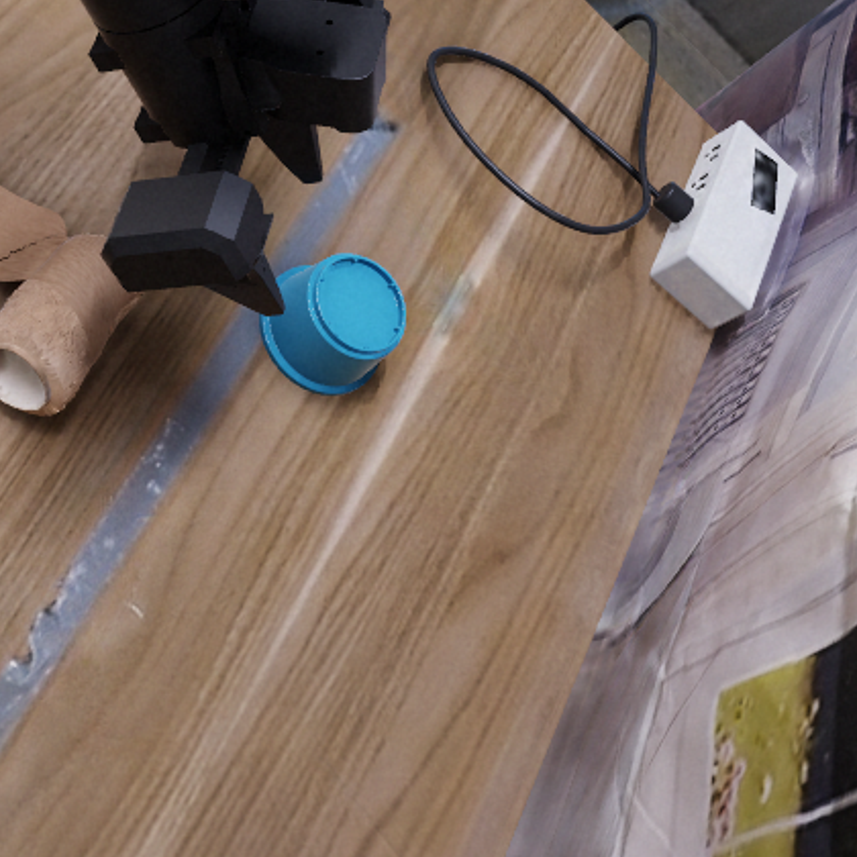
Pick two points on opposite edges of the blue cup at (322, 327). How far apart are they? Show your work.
Real size ≈ 7.9 cm
Opposite edges: (279, 371), (383, 267)
Apparent size = sqrt((383 - 279)^2 + (371 - 267)^2) = 147 px
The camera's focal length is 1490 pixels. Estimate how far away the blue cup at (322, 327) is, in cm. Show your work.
Depth = focal length * real size / apparent size = 1490 * 7.9 / 147 = 80.1 cm
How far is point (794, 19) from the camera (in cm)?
241.1
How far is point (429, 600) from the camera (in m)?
0.816
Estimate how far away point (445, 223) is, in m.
0.913
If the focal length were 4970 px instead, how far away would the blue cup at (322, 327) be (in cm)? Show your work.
Depth = focal length * real size / apparent size = 4970 * 7.9 / 147 = 267.1 cm
